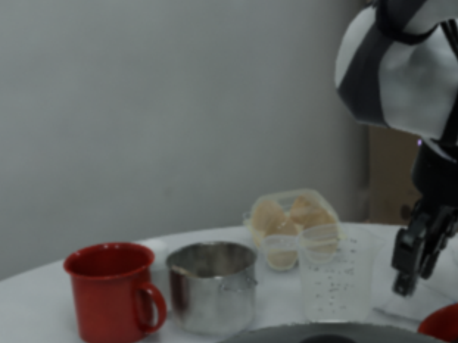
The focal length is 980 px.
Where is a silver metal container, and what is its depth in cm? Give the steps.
Pixel: (201, 303)
Edges: (169, 288), (255, 288)
Size in the image = 255 − 169 = 86 px
Physical size ≈ 8.8 cm
Depth = focal length × physical size / size in the image = 980 × 8.8 / 86 = 100.3 cm
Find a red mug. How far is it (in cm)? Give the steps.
Pixel: (127, 302)
Edges: (73, 303), (155, 285)
Size in the image = √((155 − 73)² + (303 − 285)²) = 84 px
Physical size ≈ 8.6 cm
Depth = focal length × physical size / size in the image = 980 × 8.6 / 84 = 100.3 cm
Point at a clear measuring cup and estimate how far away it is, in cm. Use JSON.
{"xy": [346, 255], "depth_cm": 95.8}
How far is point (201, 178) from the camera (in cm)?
154.8
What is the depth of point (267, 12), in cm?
156.0
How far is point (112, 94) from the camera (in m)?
1.398
